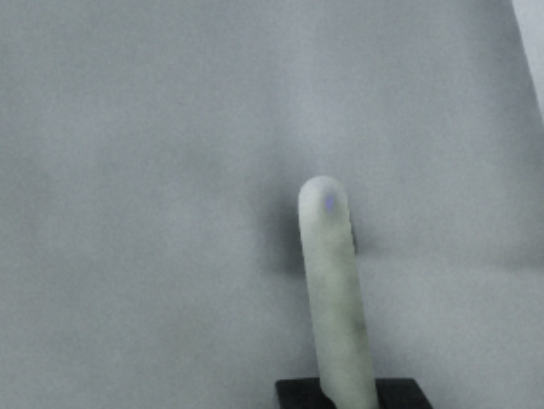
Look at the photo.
<question>Tell me the distance from the viewpoint to point (494, 160). Use mm.</question>
<answer>Roughly 205 millimeters</answer>
<question>Now find how far point (11, 127) is from point (494, 160). Use mm.</question>
<answer>Roughly 94 millimeters</answer>
<question>Estimate depth: point (272, 115). Use mm.</question>
<answer>Roughly 217 millimeters</answer>
<question>Guess how far point (138, 84) is from the lens. Use mm.</question>
<answer>Roughly 226 millimeters</answer>
